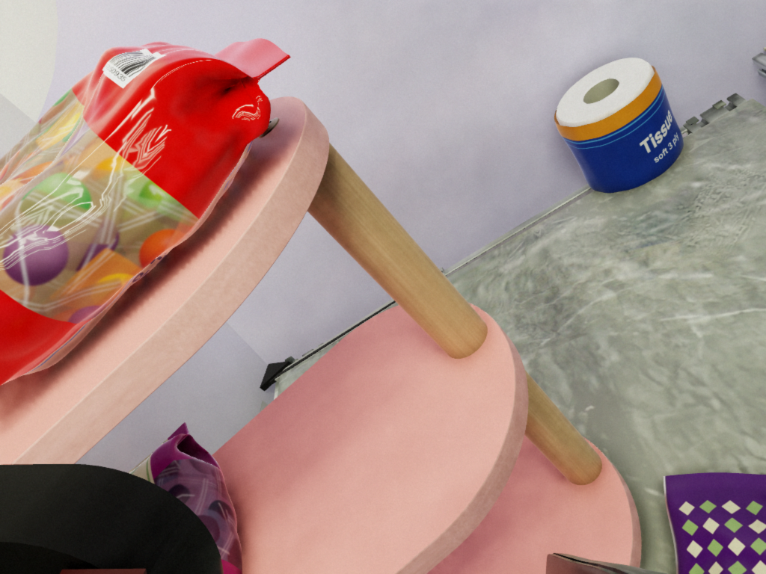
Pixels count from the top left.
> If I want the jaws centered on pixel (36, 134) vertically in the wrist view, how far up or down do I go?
Up: 66 millimeters
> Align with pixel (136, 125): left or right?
Left
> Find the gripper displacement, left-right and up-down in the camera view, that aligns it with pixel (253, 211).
Left: 41 millimeters; up: 49 millimeters
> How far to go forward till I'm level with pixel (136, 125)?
About 90 millimeters
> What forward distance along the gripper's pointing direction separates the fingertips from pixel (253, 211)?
About 97 millimeters
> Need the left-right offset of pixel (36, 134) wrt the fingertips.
Left: 149 millimeters
